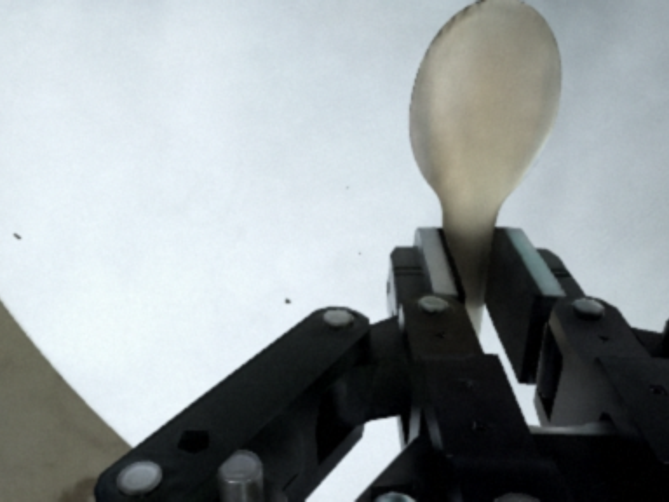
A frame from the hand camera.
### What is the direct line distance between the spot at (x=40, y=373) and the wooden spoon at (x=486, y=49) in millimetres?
1245mm

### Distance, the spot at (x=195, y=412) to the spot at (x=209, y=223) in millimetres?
216mm

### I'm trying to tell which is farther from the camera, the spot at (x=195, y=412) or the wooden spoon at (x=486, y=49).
the wooden spoon at (x=486, y=49)

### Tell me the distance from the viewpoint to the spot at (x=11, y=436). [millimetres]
1279mm

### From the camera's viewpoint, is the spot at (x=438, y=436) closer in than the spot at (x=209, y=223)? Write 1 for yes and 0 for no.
1

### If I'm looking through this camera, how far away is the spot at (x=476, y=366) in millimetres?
101mm

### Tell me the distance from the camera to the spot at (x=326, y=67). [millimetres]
277mm

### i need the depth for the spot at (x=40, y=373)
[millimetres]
1216mm

